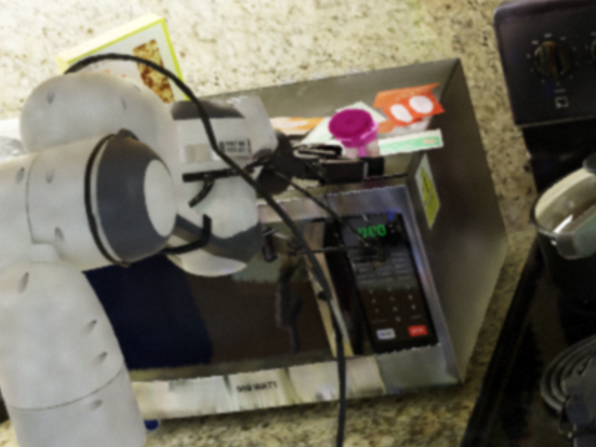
Of the spot at pixel (123, 36) and the spot at pixel (341, 384), which lies nearer to the camera? Return JSON.
Answer:
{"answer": "spot at pixel (341, 384)"}
Say how far the spot at pixel (470, 150) is from the spot at pixel (184, 178). Use m. Return JSON.
Answer:
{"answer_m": 0.61}
How far is the spot at pixel (307, 80) from me, looking through this camera in m? Return JSON.
Answer:
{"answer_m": 3.06}
The spot at pixel (470, 150) further away than the spot at pixel (184, 178)? Return JSON.
Answer:
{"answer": true}
What's the z-distance of the spot at pixel (411, 133) from the camera in m? Return JSON.
Answer:
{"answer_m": 2.82}
distance from camera to the spot at pixel (230, 407) in m? Return JSON.
Answer:
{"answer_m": 2.90}
